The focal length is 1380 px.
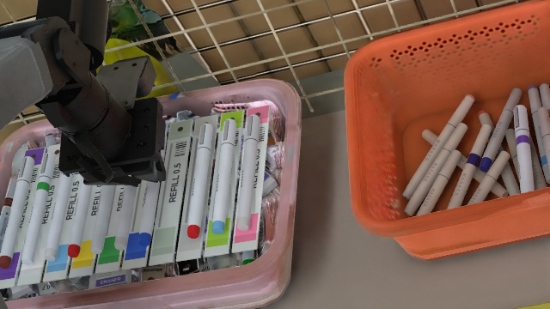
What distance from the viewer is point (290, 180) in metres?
1.344

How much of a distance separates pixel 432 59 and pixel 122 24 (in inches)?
14.25

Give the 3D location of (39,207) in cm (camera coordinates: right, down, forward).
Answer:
(-24.4, 5.5, 143.1)

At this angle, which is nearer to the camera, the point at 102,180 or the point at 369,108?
the point at 102,180

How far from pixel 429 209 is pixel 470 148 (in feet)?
0.299

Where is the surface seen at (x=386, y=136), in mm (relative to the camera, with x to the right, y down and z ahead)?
(114, -18, 1417)

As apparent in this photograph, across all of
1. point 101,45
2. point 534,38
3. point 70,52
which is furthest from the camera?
point 534,38

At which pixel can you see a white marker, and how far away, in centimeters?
(153,193), 138.8 centimeters

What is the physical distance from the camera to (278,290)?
1.361 m

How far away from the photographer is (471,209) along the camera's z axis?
124.2cm

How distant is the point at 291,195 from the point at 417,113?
0.206 meters

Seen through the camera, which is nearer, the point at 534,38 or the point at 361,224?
the point at 361,224

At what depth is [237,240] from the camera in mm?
1326

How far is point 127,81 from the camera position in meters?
1.343

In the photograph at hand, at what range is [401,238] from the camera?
1300 millimetres

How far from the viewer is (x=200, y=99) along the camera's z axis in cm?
146.7

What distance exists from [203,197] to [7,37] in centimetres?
28.6

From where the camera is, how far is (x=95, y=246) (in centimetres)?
136.8
